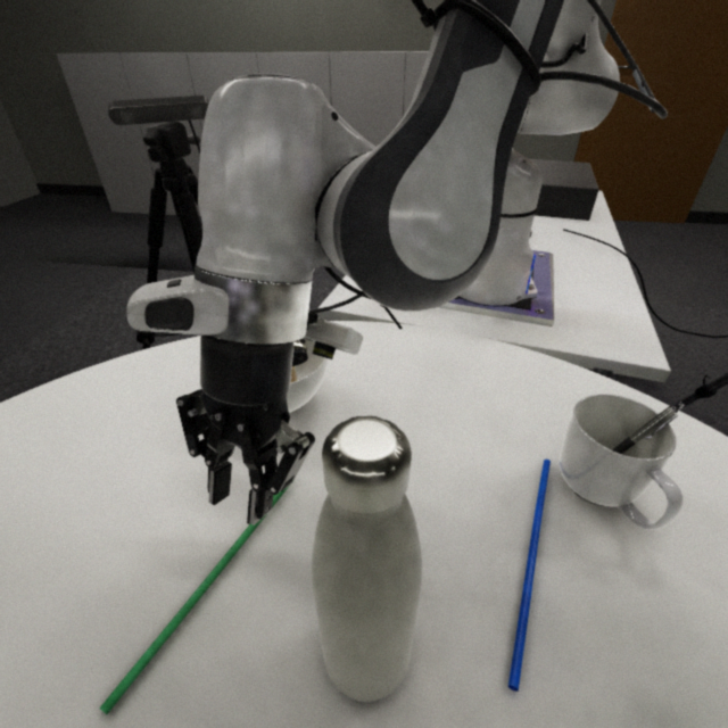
- lens-to-blue stick located at (522, 615) distance: 365 millimeters
- further back: the white cup located at (610, 470) or the grey bottle located at (354, 614): the white cup
- distance camera to the green stick located at (106, 705): 316 millimeters
- the white cup located at (610, 470) → point (81, 418) length: 640 millimeters
- shallower of point (287, 378) and point (645, 487): point (287, 378)
